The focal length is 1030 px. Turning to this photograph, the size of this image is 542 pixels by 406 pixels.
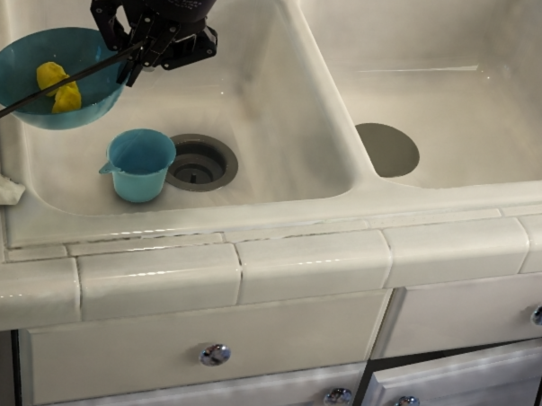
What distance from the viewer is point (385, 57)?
5.065 feet

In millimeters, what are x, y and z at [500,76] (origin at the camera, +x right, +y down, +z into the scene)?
(354, -195, 1588)

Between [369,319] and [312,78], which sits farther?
[312,78]

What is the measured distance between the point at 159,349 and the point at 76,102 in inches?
10.53

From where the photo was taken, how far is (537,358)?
126.3 centimetres

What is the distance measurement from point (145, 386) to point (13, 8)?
1.697 ft

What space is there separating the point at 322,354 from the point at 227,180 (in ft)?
1.038

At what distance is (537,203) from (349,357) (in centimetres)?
27.3

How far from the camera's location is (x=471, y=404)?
4.255 feet

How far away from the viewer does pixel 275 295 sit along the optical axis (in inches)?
40.91

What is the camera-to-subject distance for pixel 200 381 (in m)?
1.135

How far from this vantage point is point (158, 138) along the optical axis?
132.9cm

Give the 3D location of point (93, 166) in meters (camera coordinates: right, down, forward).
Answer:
(-0.231, -0.048, 1.356)

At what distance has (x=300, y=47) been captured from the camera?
1307 millimetres

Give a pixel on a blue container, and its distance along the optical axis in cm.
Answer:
(130, 171), 135.7 cm

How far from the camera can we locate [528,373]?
128.3 centimetres

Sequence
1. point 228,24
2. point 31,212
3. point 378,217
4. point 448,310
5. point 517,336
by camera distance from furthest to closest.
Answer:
point 228,24 > point 517,336 > point 448,310 > point 378,217 > point 31,212
